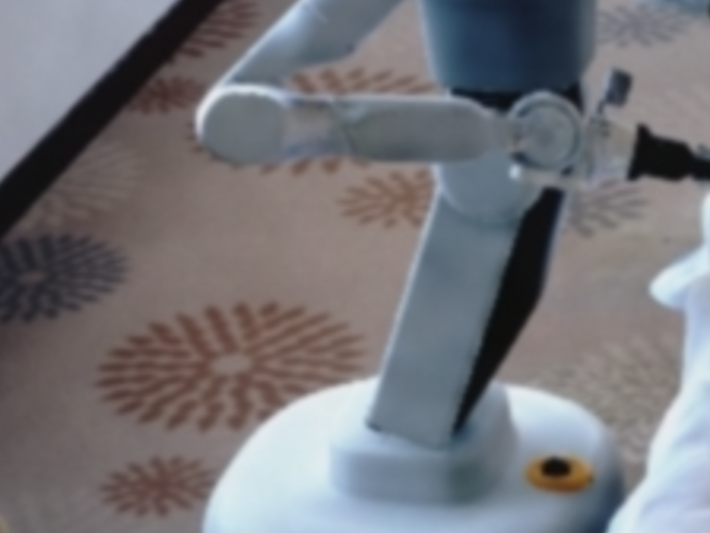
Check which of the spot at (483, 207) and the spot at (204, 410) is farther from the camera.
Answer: The spot at (204, 410), by depth.
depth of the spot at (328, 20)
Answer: Roughly 9.6 ft from the viewpoint.
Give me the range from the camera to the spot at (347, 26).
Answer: About 9.7 ft from the camera.
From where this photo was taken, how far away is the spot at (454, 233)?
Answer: The camera is 10.7 ft from the spot at (454, 233).
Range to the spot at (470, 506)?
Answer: Looks like 11.3 ft.
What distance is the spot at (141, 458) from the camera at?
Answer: I'd estimate 13.7 ft.
